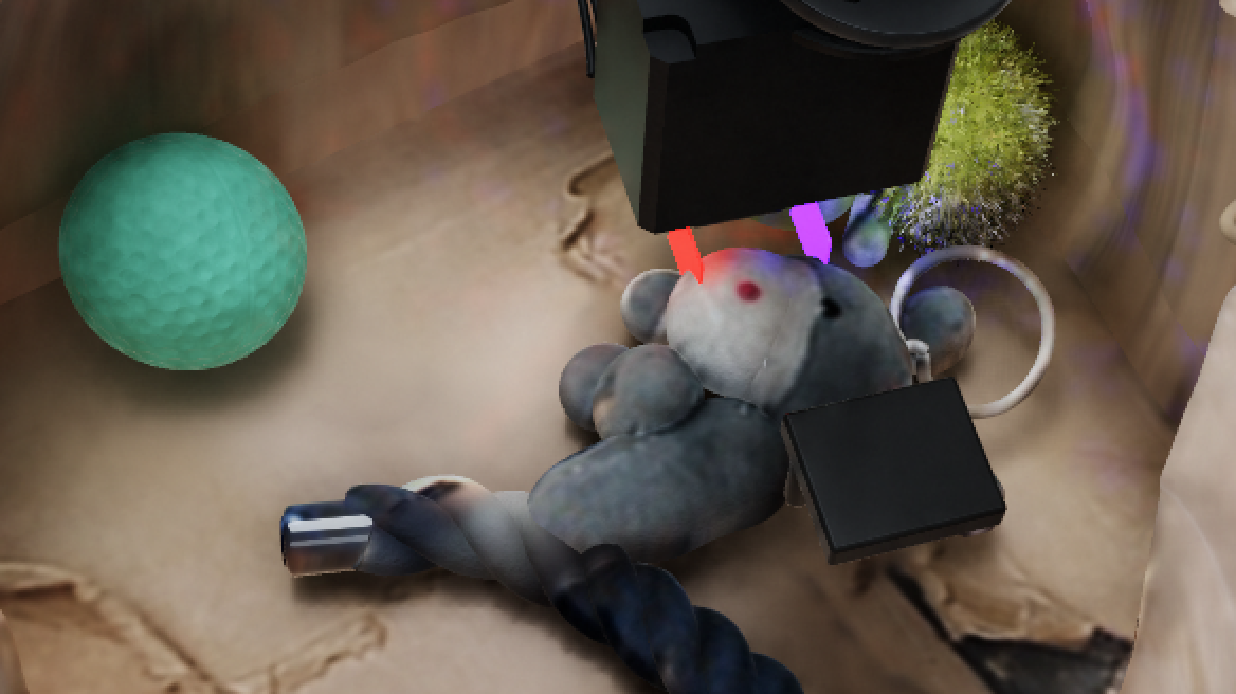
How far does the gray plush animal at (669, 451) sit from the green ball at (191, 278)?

8.8 cm

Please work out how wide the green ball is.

4.2 cm

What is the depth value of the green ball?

38.6 cm

